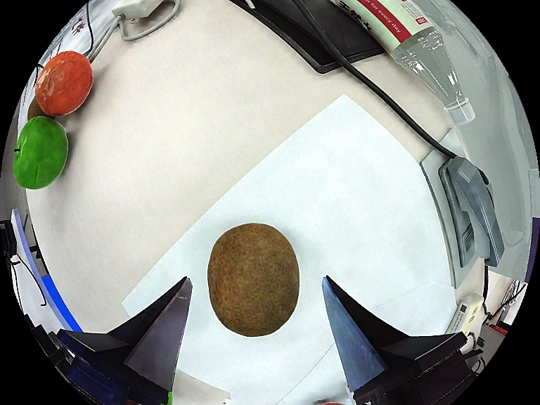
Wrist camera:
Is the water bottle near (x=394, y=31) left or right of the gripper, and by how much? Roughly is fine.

right by 12 centimeters

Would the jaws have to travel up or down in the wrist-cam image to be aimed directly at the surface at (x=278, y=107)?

up

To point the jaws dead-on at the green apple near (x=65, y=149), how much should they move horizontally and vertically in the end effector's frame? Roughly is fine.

left by 22 centimeters, up by 10 centimeters

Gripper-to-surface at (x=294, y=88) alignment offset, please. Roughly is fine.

right by 3 centimeters, up by 12 centimeters

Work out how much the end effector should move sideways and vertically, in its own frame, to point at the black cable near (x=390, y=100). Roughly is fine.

right by 11 centimeters, up by 12 centimeters

